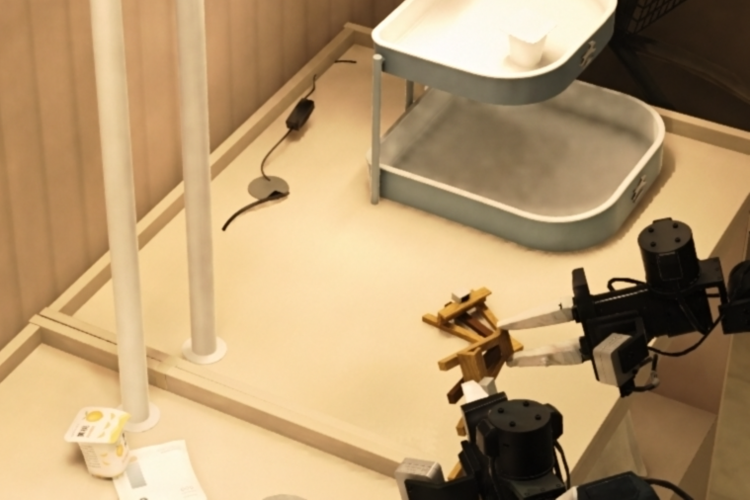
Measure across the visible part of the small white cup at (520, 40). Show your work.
Physical size ≈ 7.6 cm
Endpoints: (510, 62), (535, 11)
Size in the image = √((535 − 510)² + (62 − 11)²) = 57 px
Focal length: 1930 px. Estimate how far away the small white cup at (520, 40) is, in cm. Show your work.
Depth = focal length × physical size ÷ size in the image = 1930 × 7.6 ÷ 57 = 257.3 cm
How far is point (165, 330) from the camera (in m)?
2.496
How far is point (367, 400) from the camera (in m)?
2.376
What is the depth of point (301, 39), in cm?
295.3
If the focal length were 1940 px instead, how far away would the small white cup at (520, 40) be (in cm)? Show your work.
Depth = focal length × physical size ÷ size in the image = 1940 × 7.6 ÷ 57 = 258.7 cm
